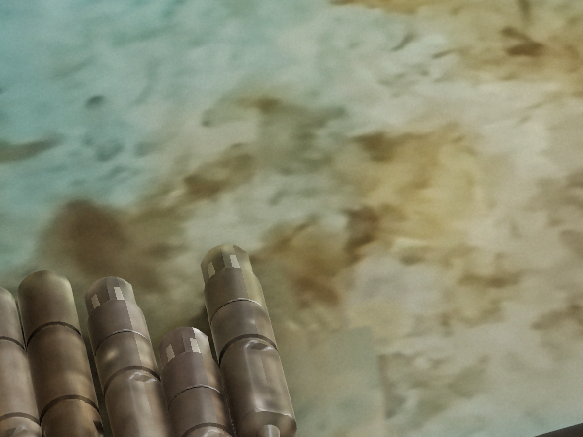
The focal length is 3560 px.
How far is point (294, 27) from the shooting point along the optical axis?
3.916 feet

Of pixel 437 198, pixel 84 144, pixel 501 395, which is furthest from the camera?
pixel 84 144

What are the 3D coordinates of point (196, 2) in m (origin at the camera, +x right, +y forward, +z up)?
(-0.033, 1.223, 0.074)

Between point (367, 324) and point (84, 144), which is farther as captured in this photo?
point (84, 144)

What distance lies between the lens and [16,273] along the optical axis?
111.7cm

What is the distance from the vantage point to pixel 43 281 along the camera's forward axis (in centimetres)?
107.7

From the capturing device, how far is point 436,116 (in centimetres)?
112.9

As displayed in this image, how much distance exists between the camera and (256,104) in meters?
1.161

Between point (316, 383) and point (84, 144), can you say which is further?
point (84, 144)

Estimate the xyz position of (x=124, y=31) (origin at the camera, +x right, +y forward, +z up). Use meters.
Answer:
(-0.057, 1.219, 0.064)

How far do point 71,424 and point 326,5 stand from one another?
238 millimetres

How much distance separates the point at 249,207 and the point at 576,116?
0.106 metres

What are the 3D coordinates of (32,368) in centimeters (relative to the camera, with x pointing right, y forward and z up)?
(-7.6, 104.9, -4.4)

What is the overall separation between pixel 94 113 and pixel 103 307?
0.451 ft

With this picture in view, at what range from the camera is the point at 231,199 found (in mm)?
1120

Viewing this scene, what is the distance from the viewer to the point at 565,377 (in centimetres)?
100.6

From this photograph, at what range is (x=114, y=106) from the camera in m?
1.182

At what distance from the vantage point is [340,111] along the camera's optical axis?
1.145 metres

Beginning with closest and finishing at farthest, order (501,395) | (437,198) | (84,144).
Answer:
(501,395)
(437,198)
(84,144)

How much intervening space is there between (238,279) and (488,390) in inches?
3.52

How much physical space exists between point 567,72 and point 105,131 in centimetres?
15.5

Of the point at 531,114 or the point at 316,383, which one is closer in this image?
the point at 316,383

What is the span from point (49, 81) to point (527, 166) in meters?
0.192
